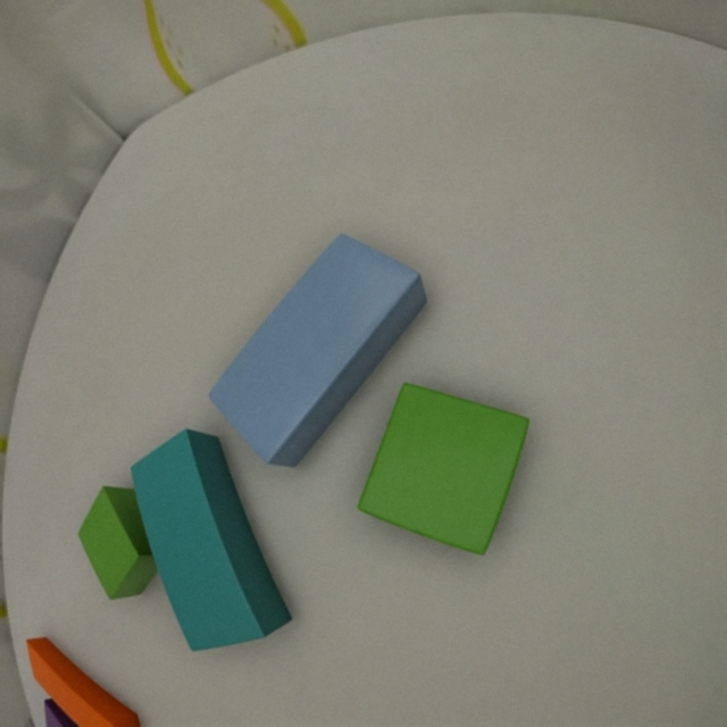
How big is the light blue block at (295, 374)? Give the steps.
True size ≈ 5.7 cm
Endpoints: (244, 439), (390, 256)
Size in pixels = √((390 − 244)² + (439 − 256)²) = 234 px
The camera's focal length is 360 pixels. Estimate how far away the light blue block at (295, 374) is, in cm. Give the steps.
Distance from the camera = focal length × true size / size in pixels = 360 × 5.7 / 234 = 8.8 cm
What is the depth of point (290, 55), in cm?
19.5
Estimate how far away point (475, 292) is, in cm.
9.2
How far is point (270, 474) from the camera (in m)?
0.09
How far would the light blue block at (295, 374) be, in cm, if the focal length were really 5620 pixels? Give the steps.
Distance from the camera = focal length × true size / size in pixels = 5620 × 5.7 / 234 = 136.9 cm
